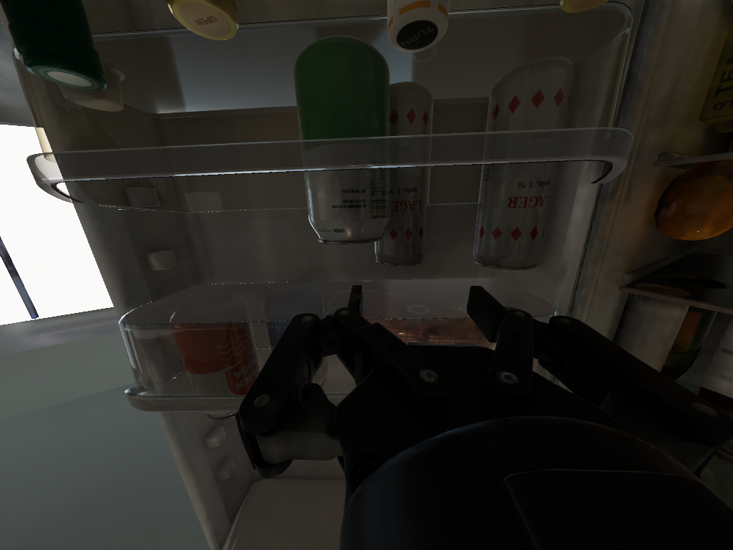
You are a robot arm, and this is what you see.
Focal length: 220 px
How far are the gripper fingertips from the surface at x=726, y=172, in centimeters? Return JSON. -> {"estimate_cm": 41.1}
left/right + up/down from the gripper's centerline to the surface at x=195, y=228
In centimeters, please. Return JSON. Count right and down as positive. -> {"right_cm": -24.4, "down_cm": -3.1}
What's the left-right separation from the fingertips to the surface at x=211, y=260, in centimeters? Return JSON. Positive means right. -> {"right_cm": -23.4}
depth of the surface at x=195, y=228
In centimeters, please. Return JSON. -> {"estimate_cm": 27.0}
